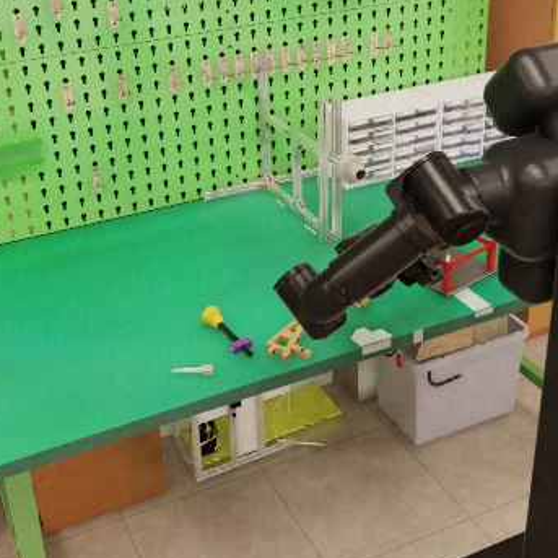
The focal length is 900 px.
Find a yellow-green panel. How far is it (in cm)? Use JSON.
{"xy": [298, 412], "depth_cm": 298.6}
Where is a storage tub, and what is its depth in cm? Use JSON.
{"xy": [457, 381], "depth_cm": 280.8}
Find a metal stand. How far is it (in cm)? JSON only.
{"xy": [353, 166], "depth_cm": 219.7}
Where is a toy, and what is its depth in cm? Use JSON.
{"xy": [213, 316], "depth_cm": 202.7}
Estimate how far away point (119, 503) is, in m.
2.652
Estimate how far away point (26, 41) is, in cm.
230.7
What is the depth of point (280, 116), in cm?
269.4
